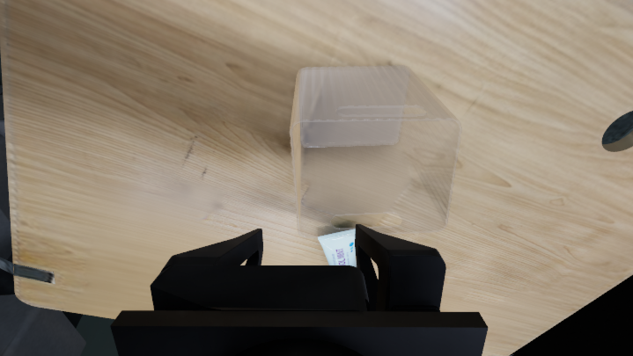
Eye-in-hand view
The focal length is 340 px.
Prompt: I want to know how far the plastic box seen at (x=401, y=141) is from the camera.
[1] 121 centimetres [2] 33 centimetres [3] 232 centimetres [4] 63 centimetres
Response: [2] 33 centimetres

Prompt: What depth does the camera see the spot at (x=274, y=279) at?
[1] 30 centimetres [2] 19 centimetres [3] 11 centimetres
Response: [3] 11 centimetres

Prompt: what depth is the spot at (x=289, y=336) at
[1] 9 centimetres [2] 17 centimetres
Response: [1] 9 centimetres

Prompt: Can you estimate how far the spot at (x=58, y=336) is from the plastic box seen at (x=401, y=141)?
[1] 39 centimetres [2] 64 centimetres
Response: [2] 64 centimetres

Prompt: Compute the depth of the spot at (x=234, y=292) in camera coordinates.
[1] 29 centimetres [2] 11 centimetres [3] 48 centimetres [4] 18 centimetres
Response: [2] 11 centimetres

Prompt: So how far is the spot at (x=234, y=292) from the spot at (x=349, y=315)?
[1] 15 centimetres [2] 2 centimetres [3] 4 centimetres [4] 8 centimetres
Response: [3] 4 centimetres

